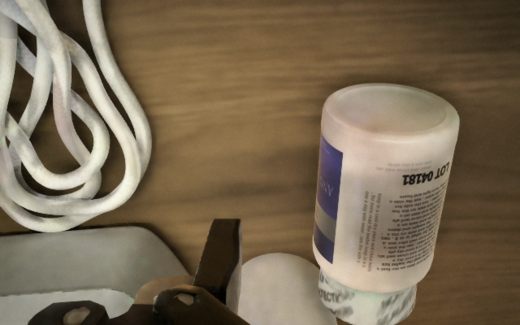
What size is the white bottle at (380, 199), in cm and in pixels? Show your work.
Physical size ≈ 7.6 cm
Endpoints: (369, 292), (395, 83)
Apparent size = sqrt((395 - 369)^2 + (292 - 83)^2) = 211 px
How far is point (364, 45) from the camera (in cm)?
21.8
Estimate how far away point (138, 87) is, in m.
0.23
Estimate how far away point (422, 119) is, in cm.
19.8
